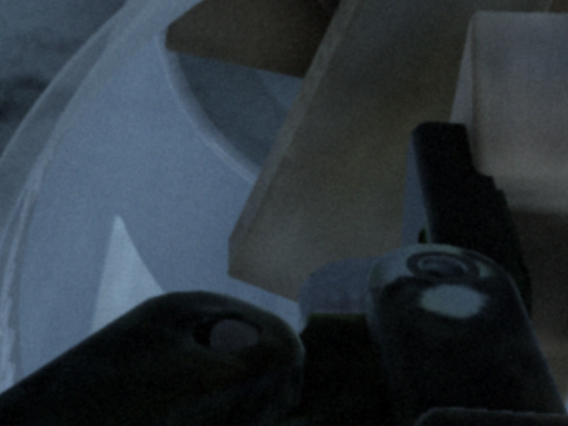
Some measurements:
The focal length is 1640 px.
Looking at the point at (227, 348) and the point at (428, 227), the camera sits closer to the point at (227, 348).
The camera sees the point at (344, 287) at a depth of 139 millimetres.
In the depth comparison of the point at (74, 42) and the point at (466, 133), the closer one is the point at (466, 133).
